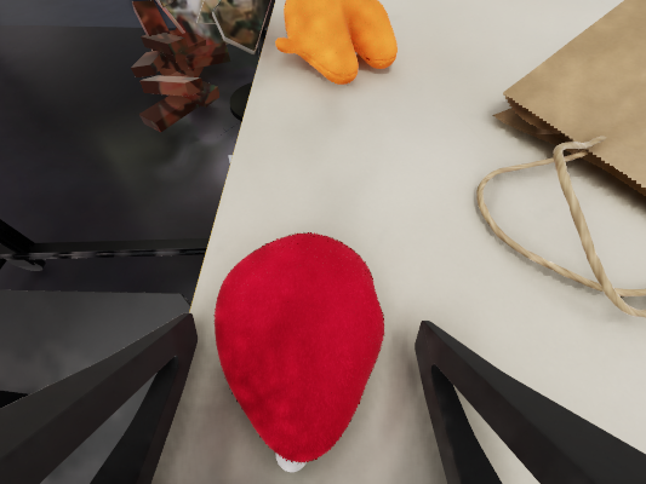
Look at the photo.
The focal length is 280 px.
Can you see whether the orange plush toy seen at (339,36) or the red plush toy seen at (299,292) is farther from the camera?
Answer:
The orange plush toy
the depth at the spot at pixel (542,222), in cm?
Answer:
16.3 centimetres
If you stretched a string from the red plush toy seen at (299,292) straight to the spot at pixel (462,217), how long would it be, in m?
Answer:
0.116 metres
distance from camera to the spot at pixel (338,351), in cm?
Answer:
8.7 centimetres
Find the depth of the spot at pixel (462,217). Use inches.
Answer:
6.4 inches
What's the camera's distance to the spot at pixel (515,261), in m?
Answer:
0.147 metres
